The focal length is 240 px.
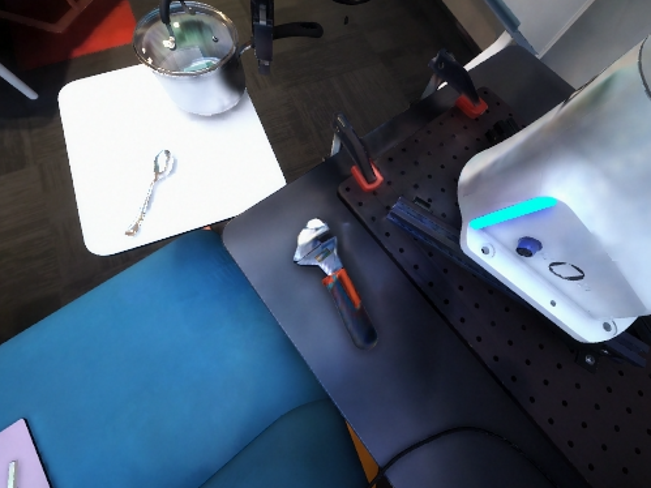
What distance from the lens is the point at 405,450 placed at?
0.786 ft

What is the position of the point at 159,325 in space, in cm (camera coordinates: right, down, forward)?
(-37.0, 18.1, 53.6)

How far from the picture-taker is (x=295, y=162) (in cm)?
117.9

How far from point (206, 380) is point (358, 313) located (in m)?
0.442

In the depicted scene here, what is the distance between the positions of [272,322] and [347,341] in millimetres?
360

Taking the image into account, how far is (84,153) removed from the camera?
1.482 feet

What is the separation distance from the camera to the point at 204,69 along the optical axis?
1.293ft

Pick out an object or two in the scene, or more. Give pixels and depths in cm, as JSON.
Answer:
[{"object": "silver spoon", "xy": [161, 167], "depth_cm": 45.1}, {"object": "black handled steel pot", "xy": [222, 90], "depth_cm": 44.4}, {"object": "adjustable wrench", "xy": [325, 260], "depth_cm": 27.3}, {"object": "glass lid", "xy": [205, 46], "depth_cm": 39.5}]

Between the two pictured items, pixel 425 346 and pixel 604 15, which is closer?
pixel 425 346

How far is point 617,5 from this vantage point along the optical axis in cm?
94.5

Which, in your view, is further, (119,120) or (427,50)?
(427,50)

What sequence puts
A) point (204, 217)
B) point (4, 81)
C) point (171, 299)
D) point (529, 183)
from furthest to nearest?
point (4, 81)
point (171, 299)
point (204, 217)
point (529, 183)

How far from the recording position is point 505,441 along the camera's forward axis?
9.70 inches

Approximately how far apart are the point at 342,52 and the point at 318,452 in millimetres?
1778

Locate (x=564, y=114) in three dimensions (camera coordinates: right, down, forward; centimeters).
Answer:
(17.3, -9.4, 16.9)

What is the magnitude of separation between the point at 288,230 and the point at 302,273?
56 millimetres

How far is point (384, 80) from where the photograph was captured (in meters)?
1.355

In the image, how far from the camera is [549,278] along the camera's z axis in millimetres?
226
